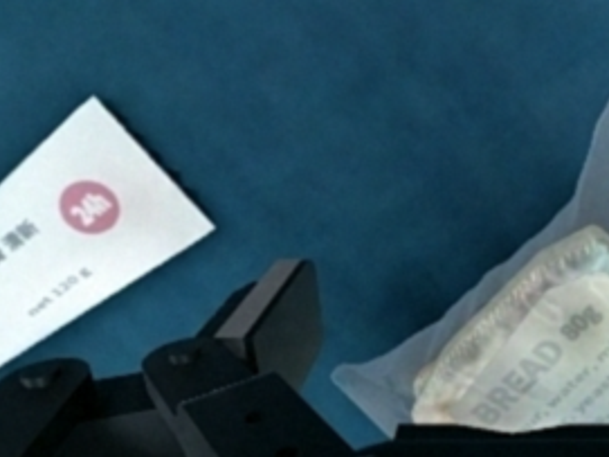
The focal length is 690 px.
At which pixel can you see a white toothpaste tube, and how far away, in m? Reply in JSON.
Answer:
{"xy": [68, 248], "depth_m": 0.259}

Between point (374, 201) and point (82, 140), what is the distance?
9.2 cm

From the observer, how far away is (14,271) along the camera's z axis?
0.866 ft

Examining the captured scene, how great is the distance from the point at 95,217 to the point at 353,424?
0.117 meters

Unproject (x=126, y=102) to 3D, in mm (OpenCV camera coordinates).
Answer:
(-51, -39, 249)

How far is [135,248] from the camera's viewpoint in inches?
10.12

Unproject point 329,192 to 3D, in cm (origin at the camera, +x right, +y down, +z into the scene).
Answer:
(1.0, -1.2, 24.0)

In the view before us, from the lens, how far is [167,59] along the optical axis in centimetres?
23.9

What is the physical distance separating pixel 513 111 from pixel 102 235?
140 millimetres

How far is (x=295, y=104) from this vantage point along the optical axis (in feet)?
0.761

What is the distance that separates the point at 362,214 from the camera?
9.44 inches

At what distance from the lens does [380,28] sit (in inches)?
8.44

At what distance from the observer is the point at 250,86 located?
0.234m

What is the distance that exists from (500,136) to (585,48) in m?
0.038

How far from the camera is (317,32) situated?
221 mm
